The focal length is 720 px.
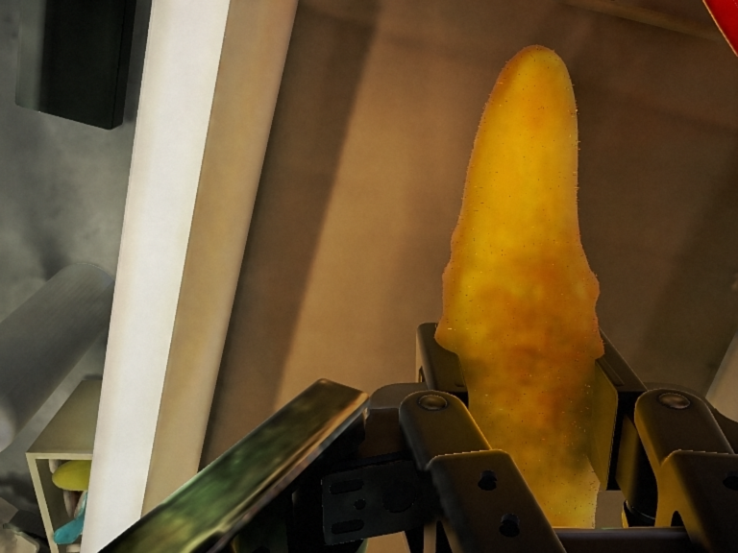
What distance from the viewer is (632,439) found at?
0.422 ft

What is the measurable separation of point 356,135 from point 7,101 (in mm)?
597

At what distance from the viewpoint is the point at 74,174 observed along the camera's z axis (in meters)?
0.691

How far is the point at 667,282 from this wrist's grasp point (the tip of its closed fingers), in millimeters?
70

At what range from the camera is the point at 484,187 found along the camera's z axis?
5.67 inches

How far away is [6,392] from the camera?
0.534 metres

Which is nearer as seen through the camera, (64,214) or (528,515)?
(528,515)

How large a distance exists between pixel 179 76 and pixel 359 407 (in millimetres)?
59

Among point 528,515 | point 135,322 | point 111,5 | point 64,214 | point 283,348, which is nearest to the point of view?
point 528,515

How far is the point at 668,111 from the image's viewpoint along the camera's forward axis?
186 millimetres

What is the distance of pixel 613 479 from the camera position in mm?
138

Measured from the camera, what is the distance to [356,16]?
17.6cm

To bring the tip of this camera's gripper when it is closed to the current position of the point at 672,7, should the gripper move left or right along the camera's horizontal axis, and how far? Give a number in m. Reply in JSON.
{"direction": "right", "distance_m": 0.038}

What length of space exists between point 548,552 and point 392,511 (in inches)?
1.71

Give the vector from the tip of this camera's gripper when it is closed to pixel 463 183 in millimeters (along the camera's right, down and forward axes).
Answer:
(-7, -45, 22)

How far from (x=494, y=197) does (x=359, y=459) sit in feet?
0.192

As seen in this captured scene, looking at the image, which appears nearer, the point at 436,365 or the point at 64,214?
the point at 436,365

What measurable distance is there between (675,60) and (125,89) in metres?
0.562

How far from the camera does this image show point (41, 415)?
0.803m

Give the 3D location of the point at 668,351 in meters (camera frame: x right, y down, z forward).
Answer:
(0.092, 0.023, 0.221)

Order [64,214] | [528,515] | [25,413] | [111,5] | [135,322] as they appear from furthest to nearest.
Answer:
1. [64,214]
2. [111,5]
3. [25,413]
4. [135,322]
5. [528,515]

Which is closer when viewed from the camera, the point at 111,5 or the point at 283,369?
the point at 283,369

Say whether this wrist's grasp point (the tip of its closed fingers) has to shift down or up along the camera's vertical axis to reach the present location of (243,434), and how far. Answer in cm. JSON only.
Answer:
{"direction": "down", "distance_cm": 3.0}

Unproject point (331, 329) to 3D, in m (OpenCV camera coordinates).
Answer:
(-0.011, 0.016, 0.210)

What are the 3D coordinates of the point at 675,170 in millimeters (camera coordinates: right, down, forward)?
(83, -29, 194)

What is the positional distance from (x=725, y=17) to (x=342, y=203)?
0.430 feet

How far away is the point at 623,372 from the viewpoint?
0.140 meters
